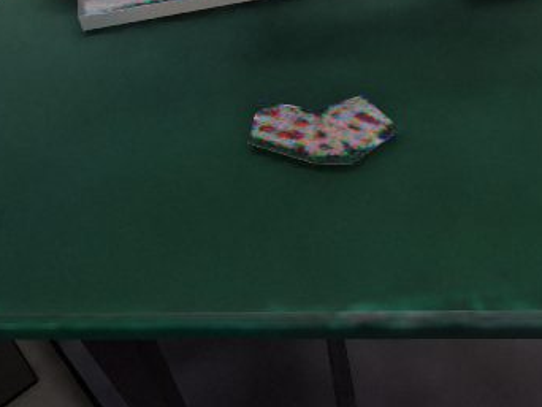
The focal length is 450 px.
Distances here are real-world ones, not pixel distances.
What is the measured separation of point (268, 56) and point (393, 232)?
94mm

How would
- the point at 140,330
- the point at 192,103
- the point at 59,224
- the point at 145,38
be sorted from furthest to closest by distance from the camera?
the point at 145,38
the point at 192,103
the point at 59,224
the point at 140,330

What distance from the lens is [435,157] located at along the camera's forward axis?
134 millimetres

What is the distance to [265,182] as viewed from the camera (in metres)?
0.13

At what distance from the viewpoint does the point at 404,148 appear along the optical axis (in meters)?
0.14

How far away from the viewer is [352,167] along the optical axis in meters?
0.13

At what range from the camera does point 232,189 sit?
4.98 inches

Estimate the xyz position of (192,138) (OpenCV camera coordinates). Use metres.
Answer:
(-0.025, -0.021, 0.143)

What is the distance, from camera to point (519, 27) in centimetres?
18.5

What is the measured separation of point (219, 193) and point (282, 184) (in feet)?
0.06

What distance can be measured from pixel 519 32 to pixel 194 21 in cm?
12.9

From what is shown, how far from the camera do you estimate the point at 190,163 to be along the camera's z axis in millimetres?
134

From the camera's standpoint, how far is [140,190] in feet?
0.42

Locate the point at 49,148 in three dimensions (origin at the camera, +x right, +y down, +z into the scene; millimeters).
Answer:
(-72, -18, 141)

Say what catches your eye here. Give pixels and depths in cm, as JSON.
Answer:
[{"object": "small red white scrap", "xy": [341, 124], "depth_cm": 14.2}]

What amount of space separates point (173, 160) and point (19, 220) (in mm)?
47

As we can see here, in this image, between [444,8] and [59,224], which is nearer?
[59,224]

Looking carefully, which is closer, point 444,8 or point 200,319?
point 200,319
